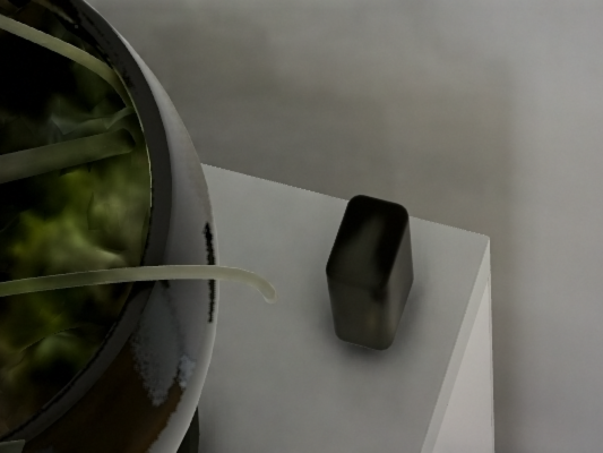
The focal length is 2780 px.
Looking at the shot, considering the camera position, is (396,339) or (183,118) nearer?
(396,339)

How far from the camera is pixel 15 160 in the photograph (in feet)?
3.175

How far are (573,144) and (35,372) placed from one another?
40.4 cm

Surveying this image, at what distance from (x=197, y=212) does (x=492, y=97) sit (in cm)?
32.0

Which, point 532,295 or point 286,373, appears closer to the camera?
point 286,373

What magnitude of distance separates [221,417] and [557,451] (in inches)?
19.45

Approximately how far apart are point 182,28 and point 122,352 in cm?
38.1

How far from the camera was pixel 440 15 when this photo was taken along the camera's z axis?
120.3cm

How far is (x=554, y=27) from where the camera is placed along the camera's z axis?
3.892 ft

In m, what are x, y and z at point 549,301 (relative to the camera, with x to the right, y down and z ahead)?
(0.128, 0.039, 1.434)

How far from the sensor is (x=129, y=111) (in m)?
0.978

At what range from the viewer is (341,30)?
1.239 metres

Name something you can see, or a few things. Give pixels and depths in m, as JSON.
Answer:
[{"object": "black charger", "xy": [361, 310], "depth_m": 1.127}]

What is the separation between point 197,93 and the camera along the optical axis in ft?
4.370

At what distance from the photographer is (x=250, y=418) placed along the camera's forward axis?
1.156 m

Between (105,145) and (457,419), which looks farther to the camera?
(457,419)

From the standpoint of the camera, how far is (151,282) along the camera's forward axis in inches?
36.60

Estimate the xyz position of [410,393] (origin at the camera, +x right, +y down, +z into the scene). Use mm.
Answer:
(45, 69, 1156)
